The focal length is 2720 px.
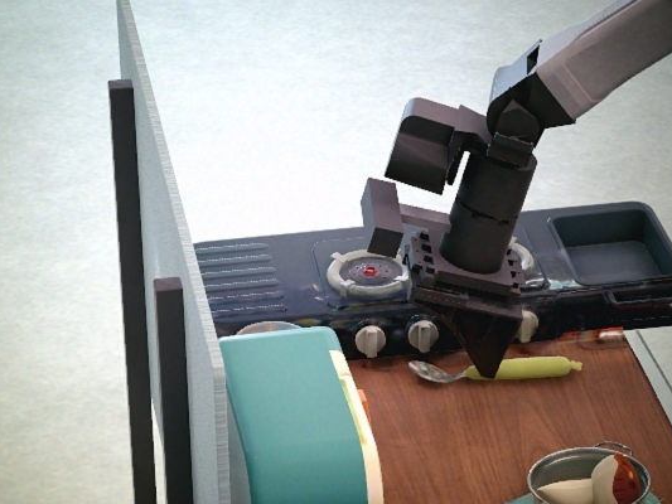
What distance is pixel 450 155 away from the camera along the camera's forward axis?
227.5cm

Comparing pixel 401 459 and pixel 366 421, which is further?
pixel 401 459

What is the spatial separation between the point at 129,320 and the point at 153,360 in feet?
0.167

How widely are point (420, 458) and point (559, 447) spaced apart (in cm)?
11.9

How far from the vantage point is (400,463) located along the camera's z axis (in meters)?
2.289

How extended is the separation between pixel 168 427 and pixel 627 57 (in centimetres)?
47.8

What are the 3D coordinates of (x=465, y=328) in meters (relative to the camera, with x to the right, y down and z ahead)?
(0.112, 0.066, 2.349)

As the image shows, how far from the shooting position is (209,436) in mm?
2025

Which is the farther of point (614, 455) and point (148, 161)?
point (148, 161)

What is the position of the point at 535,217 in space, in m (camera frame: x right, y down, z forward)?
(0.188, -0.033, 2.571)

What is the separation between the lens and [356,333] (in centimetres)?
241.5

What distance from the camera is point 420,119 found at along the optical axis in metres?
2.272

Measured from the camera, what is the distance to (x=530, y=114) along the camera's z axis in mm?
2233

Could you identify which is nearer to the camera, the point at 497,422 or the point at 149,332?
the point at 497,422

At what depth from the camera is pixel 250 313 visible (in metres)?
2.419

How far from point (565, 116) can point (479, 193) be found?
0.348ft

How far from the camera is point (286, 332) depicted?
217.7 centimetres

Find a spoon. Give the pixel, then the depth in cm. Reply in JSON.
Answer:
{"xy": [537, 363], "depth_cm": 239.4}
